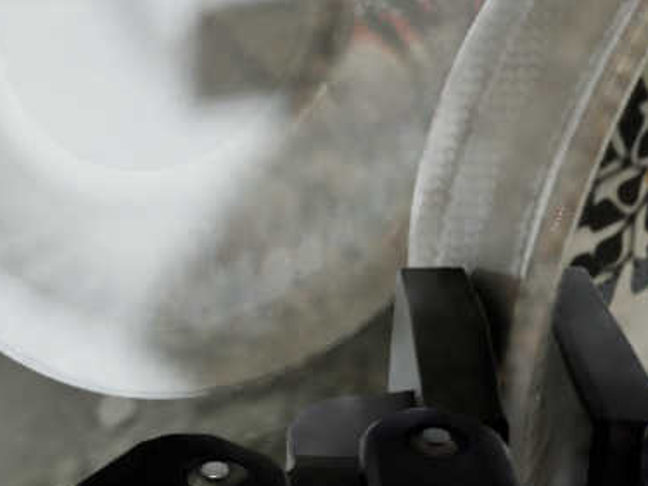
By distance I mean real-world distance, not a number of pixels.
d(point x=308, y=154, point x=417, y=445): 30.0cm
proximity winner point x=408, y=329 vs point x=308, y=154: point x=408, y=329
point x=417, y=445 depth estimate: 12.7cm
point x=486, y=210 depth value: 16.8cm
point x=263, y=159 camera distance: 42.3cm
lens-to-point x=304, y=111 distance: 42.6cm
